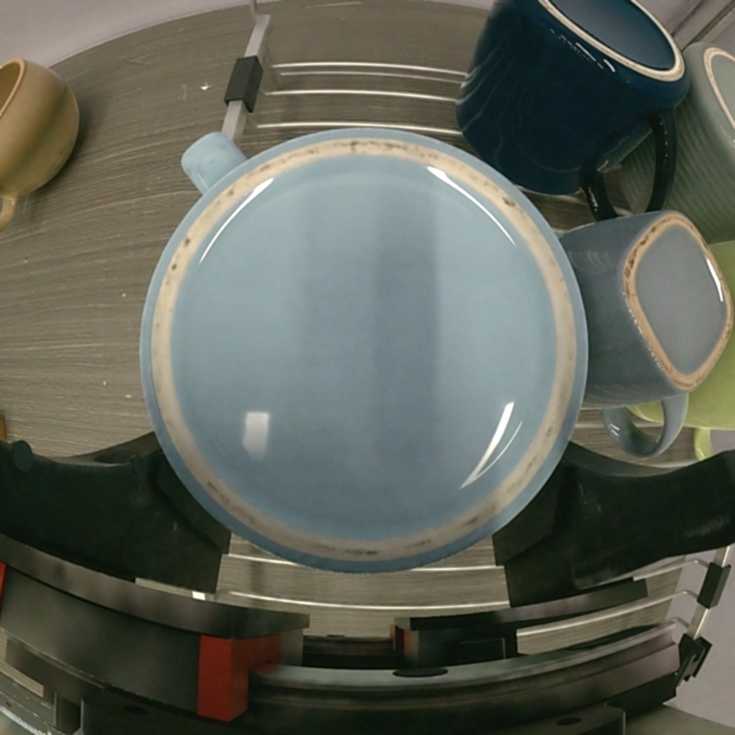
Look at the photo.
What's the depth of the light blue cup located at x=388, y=370 in this frame? -> approx. 73 mm
How far away does the metal dish rack located at x=248, y=69 sit from the point where this was shot? -> approx. 133 mm
From the camera's point of view, is the spot at x=3, y=239 or the dark blue cup located at x=585, y=74 farther away? -> the spot at x=3, y=239
checking depth order, the spot at x=701, y=616 or the small grey-blue cup located at x=664, y=267 nearer the camera? -> the small grey-blue cup located at x=664, y=267
The light blue cup located at x=388, y=370 from the metal dish rack located at x=248, y=69, distance? -> approx. 163 mm
What's the camera's distance to the spot at x=450, y=345? -> approx. 74 mm
